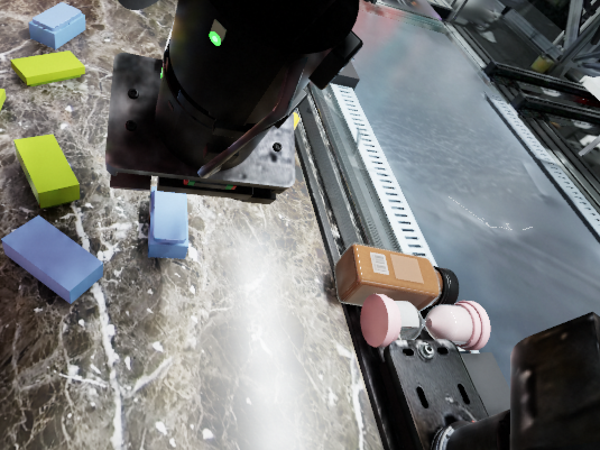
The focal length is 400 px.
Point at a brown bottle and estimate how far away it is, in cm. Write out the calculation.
Position in the image: (395, 272)
Opposite edges: (334, 270), (442, 287)
Size in pixels = √((442 − 334)² + (287 − 270)²) = 109 px
True size ≈ 9.6 cm
Depth = focal length × true size ÷ size in pixels = 400 × 9.6 ÷ 109 = 35.2 cm
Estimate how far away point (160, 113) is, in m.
0.19
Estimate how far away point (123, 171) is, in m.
0.20
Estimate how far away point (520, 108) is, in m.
0.76
